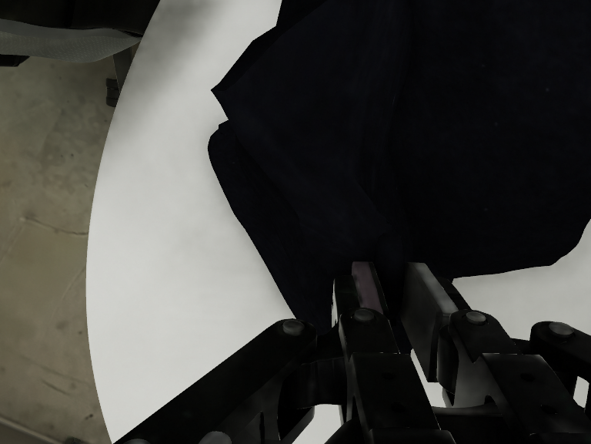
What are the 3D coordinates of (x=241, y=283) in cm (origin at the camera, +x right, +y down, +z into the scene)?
(-3.7, 4.2, 33.3)

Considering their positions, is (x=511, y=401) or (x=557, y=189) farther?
(x=557, y=189)

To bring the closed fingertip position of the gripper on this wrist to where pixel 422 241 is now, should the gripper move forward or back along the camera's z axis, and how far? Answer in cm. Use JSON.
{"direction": "forward", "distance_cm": 10.8}

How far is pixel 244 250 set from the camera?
12.82 inches

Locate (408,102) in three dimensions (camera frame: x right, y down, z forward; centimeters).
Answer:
(5.3, -5.6, 22.8)

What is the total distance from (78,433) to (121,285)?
3.693 feet

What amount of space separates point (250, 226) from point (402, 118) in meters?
0.121

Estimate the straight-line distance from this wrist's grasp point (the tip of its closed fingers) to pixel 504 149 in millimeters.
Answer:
109

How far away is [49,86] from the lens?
970 millimetres

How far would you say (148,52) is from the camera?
0.936 ft

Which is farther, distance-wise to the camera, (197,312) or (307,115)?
(197,312)

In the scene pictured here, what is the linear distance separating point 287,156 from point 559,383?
10.2cm

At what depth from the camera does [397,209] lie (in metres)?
0.234

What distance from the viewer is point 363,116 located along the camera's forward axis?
189 mm

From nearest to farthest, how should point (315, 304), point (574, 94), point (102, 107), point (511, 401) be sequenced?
point (511, 401), point (315, 304), point (574, 94), point (102, 107)

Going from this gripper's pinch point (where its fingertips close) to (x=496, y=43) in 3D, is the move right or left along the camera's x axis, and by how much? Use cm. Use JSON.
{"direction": "right", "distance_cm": 5.4}

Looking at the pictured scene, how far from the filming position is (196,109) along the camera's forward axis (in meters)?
0.296

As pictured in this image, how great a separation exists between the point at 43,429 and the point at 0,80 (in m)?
0.853

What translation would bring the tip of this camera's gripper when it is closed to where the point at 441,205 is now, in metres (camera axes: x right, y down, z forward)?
(0.046, -0.031, 0.090)

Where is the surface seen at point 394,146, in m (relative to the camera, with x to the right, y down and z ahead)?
(0.048, -0.037, 0.239)

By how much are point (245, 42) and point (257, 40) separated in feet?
0.391

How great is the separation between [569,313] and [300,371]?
0.302 metres

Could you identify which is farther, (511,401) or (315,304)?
(315,304)

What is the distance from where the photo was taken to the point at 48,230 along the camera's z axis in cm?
106.7

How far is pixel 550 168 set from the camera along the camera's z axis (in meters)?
0.231

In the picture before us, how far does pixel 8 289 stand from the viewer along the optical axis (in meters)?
1.112

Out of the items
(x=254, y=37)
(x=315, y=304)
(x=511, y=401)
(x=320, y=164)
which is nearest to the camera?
(x=511, y=401)
